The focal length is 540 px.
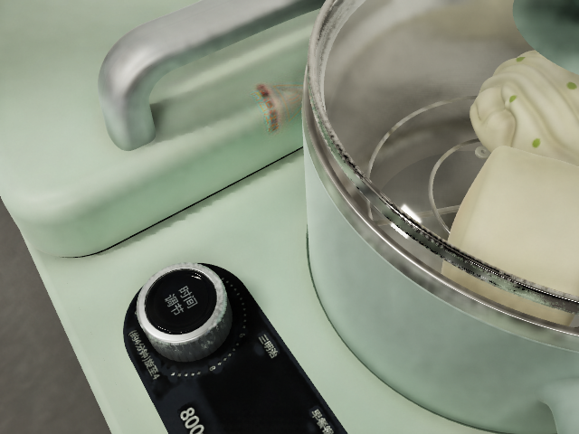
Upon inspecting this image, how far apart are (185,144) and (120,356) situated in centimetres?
8.7

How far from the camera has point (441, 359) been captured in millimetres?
153

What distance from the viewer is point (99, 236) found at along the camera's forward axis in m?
0.22

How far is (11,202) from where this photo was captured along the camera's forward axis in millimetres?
209

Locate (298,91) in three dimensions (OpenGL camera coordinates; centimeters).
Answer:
(0.4, 5.5, -23.8)

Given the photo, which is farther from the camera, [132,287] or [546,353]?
[132,287]

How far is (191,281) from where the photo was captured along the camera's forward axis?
0.20 m

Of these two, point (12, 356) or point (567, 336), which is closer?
point (567, 336)

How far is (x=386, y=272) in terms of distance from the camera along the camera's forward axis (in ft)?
0.45

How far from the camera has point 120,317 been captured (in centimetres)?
21.3

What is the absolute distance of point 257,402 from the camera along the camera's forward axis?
0.19 m

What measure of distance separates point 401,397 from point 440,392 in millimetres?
23

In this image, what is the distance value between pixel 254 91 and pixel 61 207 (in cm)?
9.3

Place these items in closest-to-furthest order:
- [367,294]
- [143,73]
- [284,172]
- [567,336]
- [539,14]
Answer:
[567,336], [539,14], [367,294], [143,73], [284,172]

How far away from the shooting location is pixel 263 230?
234mm

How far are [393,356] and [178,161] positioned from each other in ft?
0.37

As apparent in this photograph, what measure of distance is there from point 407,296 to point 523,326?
2.9cm

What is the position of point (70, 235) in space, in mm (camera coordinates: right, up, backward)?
(-88, -7, -216)

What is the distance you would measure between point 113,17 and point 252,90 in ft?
0.30

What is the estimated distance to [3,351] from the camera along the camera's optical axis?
0.872 feet

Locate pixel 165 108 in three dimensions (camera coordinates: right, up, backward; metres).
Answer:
(-0.053, 0.047, -0.230)

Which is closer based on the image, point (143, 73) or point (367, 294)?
point (367, 294)

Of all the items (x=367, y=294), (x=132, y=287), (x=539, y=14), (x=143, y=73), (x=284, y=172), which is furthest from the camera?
(x=284, y=172)
